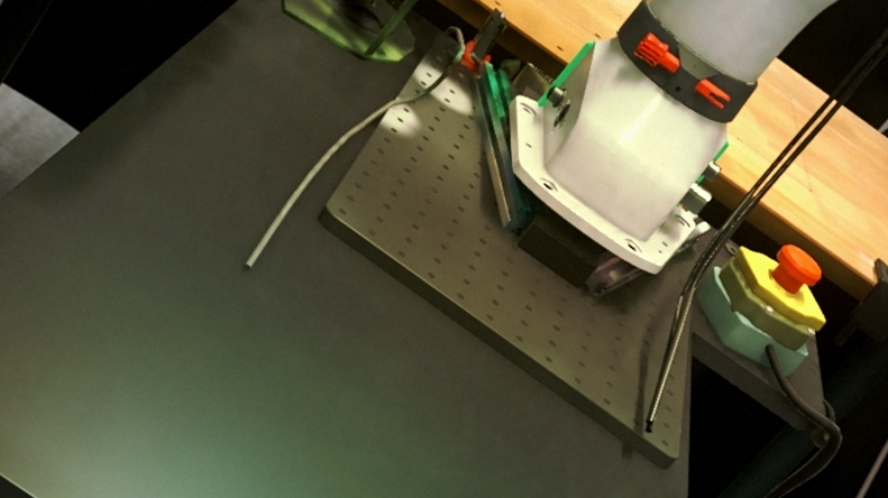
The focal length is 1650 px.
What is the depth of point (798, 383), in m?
1.433
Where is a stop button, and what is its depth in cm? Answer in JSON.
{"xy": [783, 315], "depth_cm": 139.7}
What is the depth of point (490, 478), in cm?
101.2
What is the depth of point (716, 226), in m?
2.644
